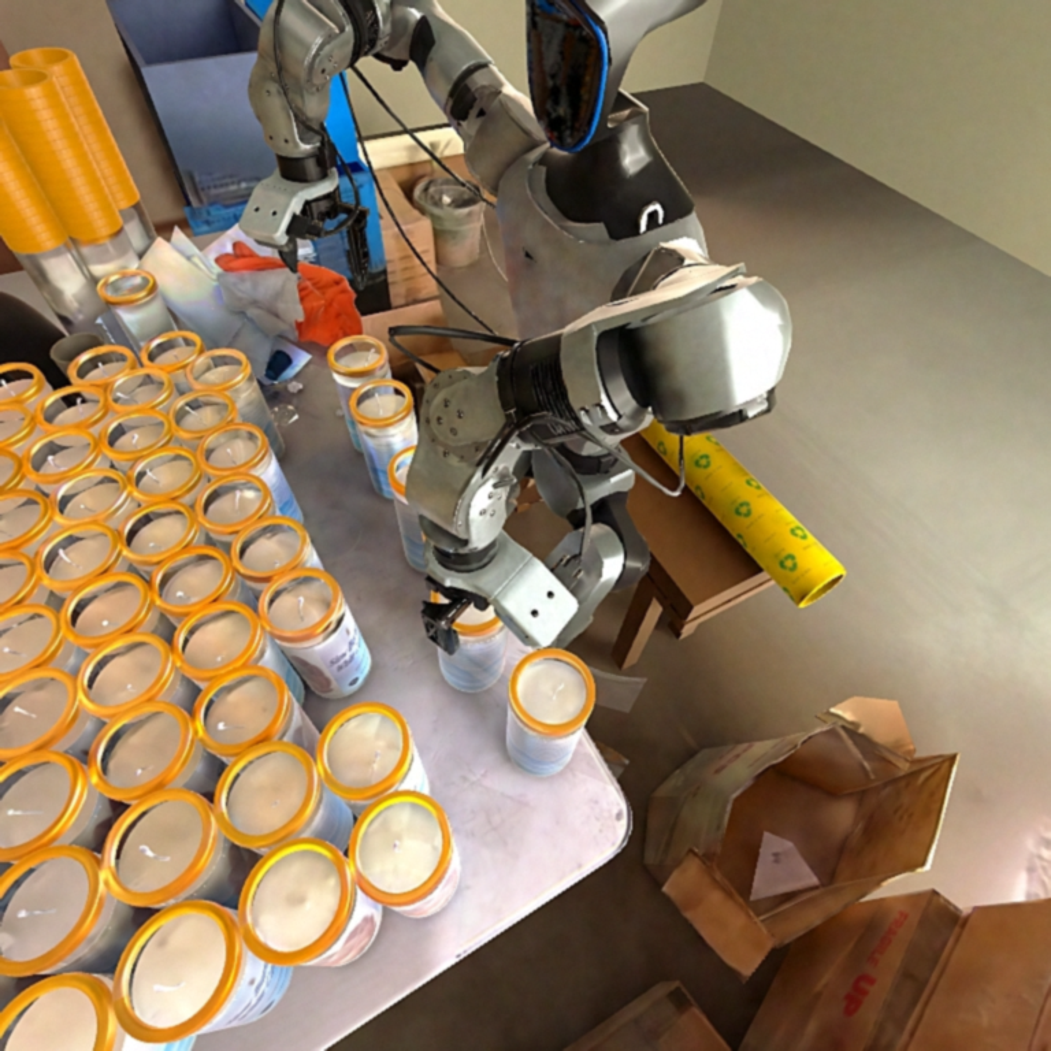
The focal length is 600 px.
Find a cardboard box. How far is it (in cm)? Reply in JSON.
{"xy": [842, 809], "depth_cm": 124.0}
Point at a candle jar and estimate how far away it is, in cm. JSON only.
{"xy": [192, 994], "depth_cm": 36.7}
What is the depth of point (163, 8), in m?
1.459
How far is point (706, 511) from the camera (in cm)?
112.6
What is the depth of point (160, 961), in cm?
37.6
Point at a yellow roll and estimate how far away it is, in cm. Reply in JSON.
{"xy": [760, 509], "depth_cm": 101.3}
